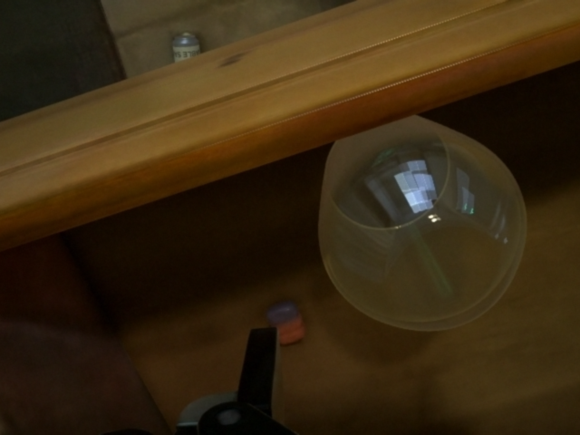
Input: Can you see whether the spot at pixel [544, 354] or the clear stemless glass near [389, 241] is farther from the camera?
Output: the spot at pixel [544, 354]
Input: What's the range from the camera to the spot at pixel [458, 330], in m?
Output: ~0.372 meters
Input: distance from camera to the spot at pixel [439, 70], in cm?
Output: ~16.7 centimeters
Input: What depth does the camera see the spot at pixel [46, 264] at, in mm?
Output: ~304 millimeters
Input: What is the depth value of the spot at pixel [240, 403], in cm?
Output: ~11.4 centimeters
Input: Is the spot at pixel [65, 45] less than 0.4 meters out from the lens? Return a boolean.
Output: false
